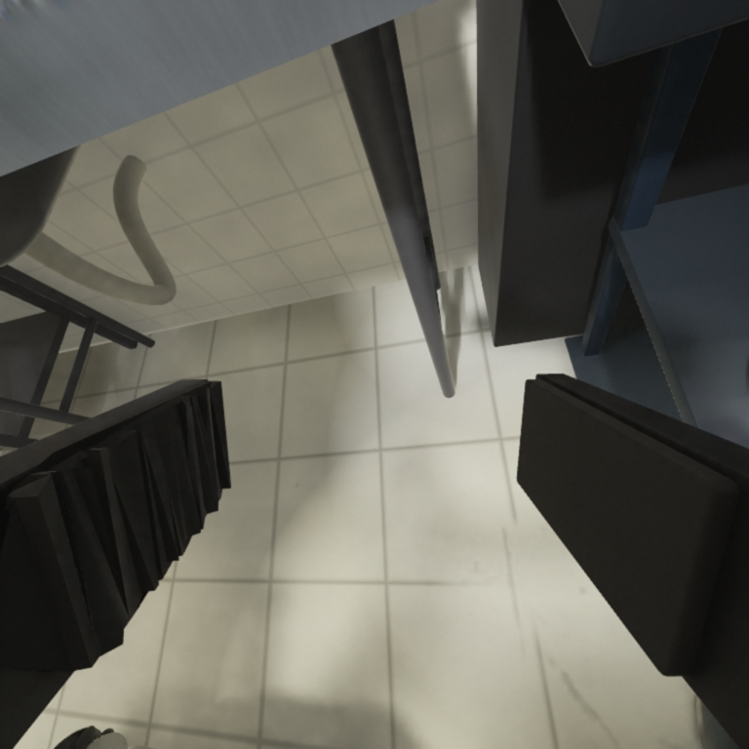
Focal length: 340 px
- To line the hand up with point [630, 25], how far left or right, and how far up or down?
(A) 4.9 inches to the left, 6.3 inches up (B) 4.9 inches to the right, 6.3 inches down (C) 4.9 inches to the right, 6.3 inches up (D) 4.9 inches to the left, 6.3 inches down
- C
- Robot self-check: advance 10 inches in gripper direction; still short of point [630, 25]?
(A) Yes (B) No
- B
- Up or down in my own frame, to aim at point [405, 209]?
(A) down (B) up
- B
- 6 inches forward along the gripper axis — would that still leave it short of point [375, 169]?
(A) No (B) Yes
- B
